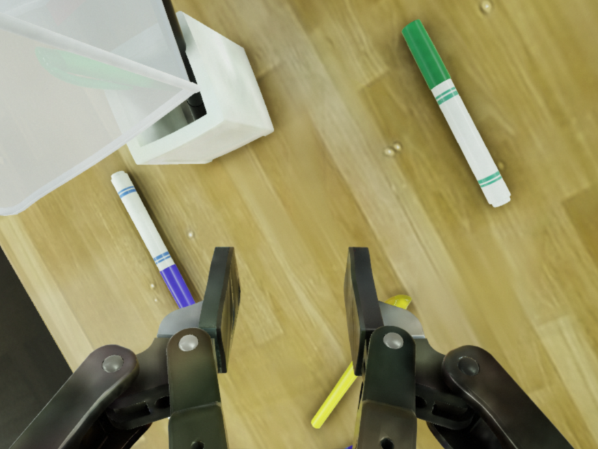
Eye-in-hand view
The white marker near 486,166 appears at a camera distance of 29.7 centimetres.
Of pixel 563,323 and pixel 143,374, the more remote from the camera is pixel 563,323.
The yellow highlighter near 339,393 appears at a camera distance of 35.2 centimetres.
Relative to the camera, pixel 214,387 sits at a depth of 10.3 centimetres.
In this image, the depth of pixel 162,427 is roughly 41.5 centimetres.
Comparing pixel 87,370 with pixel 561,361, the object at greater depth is pixel 561,361.
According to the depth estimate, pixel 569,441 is 32.4 centimetres from the camera.
